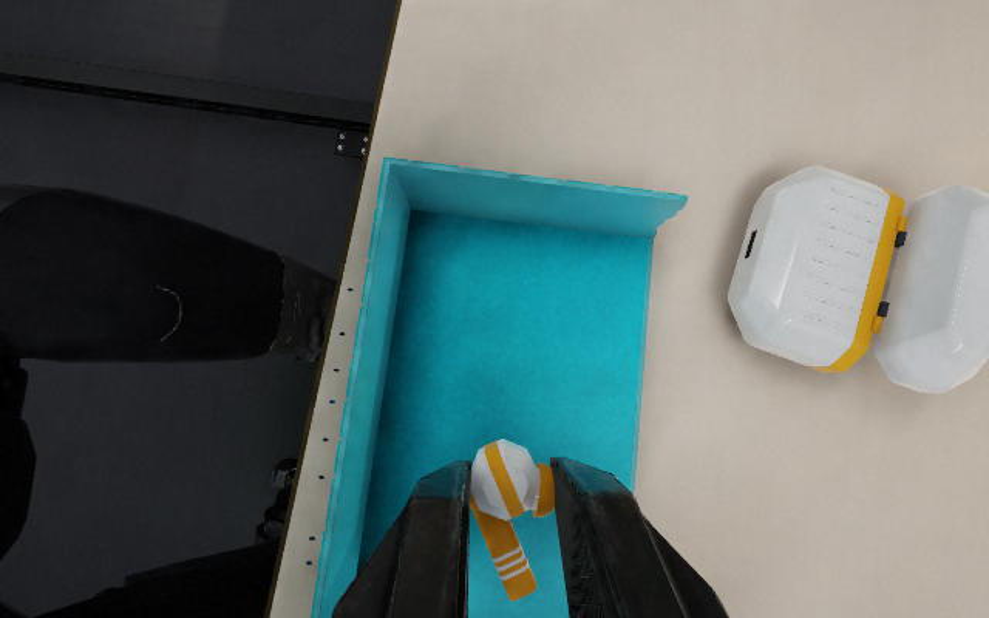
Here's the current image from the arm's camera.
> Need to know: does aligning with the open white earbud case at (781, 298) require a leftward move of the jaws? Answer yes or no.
no
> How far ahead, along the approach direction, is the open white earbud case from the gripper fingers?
2.9 centimeters
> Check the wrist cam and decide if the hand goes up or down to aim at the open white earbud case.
up
